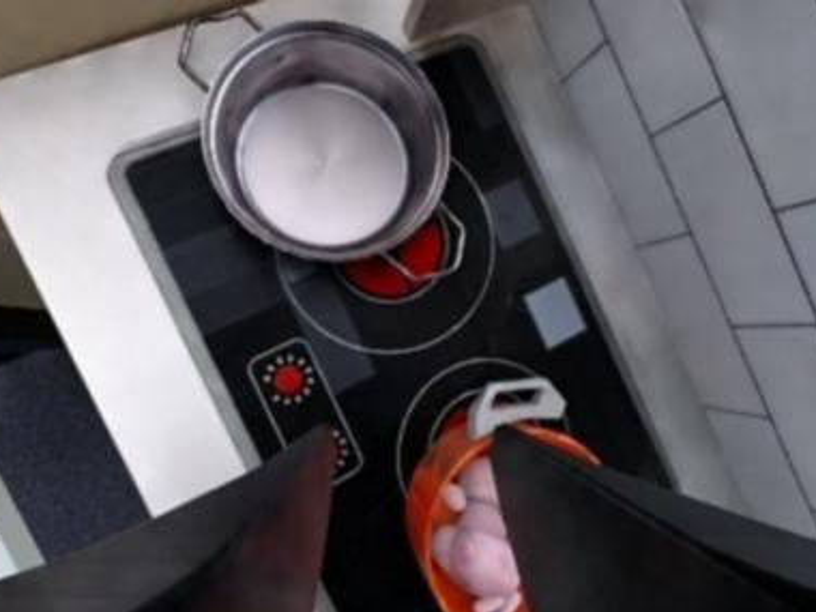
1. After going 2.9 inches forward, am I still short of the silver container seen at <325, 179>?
yes
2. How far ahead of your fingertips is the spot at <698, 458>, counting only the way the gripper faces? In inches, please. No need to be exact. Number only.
3
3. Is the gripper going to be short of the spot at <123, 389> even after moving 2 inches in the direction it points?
yes
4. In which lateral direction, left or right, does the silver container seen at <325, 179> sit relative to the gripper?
left
